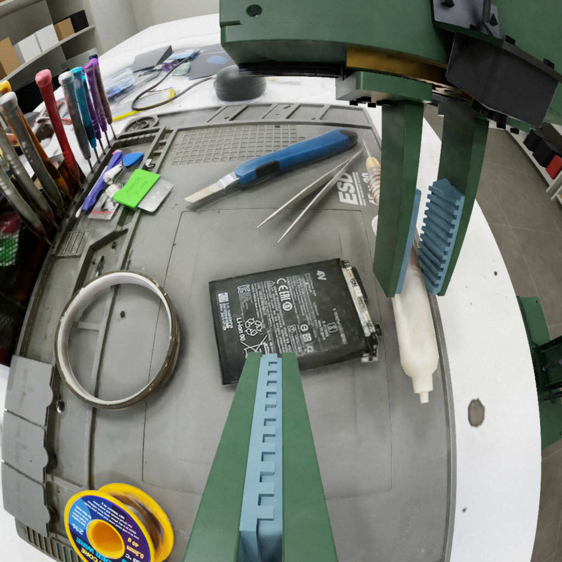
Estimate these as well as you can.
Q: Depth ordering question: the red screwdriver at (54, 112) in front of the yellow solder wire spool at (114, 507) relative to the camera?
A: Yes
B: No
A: B
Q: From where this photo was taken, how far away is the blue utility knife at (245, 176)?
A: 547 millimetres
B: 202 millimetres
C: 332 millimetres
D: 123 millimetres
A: B
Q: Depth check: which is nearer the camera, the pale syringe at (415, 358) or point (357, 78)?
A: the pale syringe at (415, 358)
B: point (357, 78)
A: B
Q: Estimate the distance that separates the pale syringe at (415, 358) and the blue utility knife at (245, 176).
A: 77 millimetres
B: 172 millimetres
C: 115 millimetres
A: B
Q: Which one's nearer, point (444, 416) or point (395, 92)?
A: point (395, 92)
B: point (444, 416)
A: A
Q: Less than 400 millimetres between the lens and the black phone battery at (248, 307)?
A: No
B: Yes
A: B
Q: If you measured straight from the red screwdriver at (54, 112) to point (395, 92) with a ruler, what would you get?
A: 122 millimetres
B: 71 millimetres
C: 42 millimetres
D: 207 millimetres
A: D
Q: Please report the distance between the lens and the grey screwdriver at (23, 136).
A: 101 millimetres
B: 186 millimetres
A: A
